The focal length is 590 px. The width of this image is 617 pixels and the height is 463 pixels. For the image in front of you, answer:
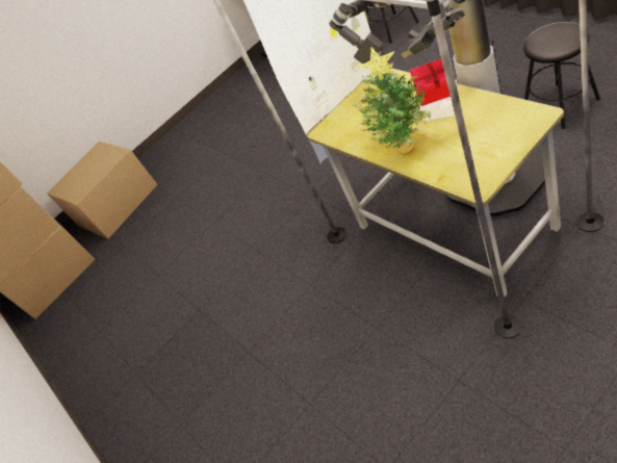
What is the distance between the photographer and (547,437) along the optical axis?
2.331 meters

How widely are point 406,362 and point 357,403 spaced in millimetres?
297

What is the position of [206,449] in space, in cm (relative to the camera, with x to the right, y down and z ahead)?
(-49.6, 106.3, 284.8)

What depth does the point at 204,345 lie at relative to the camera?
10.756ft

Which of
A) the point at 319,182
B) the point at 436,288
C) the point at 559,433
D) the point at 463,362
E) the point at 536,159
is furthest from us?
the point at 319,182

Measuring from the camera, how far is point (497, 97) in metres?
2.603

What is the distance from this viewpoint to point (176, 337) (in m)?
3.396

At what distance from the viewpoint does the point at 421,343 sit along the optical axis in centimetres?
279.8

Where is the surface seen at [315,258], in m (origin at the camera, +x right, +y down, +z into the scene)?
(0.042, 0.156, 3.399)

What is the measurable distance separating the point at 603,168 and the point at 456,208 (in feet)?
2.526

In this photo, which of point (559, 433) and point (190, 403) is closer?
point (559, 433)

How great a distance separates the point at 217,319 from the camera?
336.7 centimetres

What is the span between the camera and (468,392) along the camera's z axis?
256.3 centimetres

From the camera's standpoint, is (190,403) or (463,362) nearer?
(463,362)

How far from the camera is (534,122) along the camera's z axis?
2.425m

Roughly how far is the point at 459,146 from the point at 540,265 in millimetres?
791

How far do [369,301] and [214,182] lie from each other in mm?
1690
